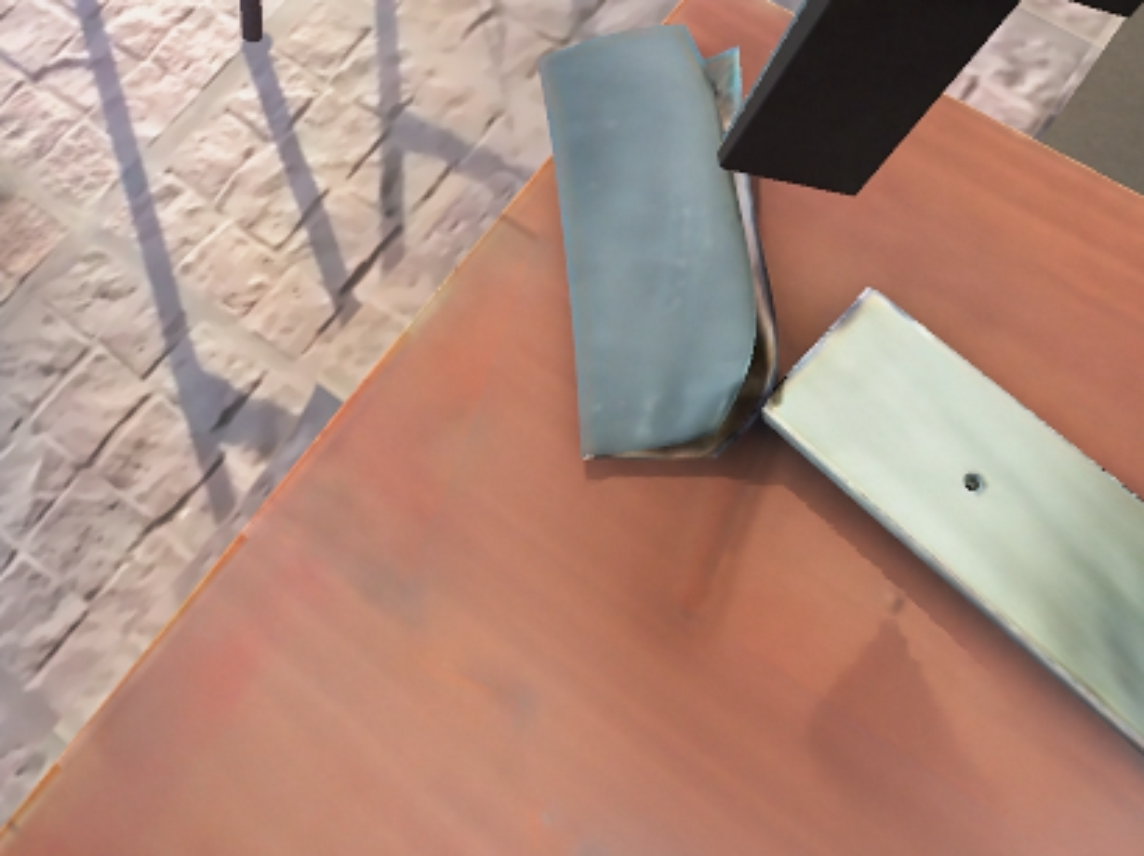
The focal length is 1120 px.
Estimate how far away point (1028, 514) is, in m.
0.29
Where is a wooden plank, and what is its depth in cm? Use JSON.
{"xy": [1092, 547], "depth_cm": 28.2}
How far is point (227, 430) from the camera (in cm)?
112.7
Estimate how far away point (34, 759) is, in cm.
101.9
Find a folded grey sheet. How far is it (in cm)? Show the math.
Pixel: (651, 319)
Opposite edges: (638, 27), (687, 459)
Size in pixels = √((687 - 638)² + (459 - 27)²) = 435 px
Actual size ≈ 13.0 cm
Depth = focal length · actual size / size in pixels = 1120 · 13.0 / 435 = 33.5 cm
